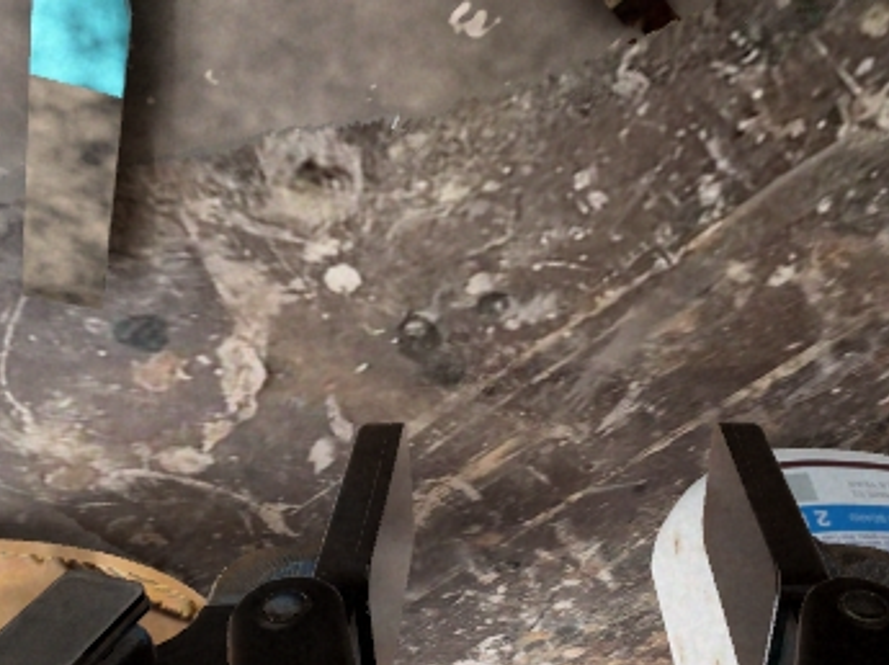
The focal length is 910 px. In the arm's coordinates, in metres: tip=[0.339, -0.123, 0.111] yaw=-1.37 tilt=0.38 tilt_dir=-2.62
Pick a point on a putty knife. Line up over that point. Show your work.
Putty knife: pixel (83, 37)
Spot straight below the gripper: (479, 36)
Offset right in the picture ≈ -0.092 m
Offset up in the picture ≈ 0.013 m
Picture right, in the arm's axes = (cos(yaw), sin(yaw)) = (cos(-1.37), sin(-1.37)) = (0.199, -0.980)
Picture up, in the arm's axes = (-sin(yaw), cos(yaw)) = (0.980, 0.199)
Move = offset right × picture right + offset up × picture up = -0.092 × (0.199, -0.980) + 0.013 × (0.980, 0.199) = (-0.006, 0.093) m
Target = tip + move = (0.339, -0.123) + (-0.006, 0.093) = (0.333, -0.030) m
Distance to move = √((-0.006)² + 0.093²) = 0.093 m
Lined up before moving (within 0.02 m)? 0.093 ≥ 0.02, so no
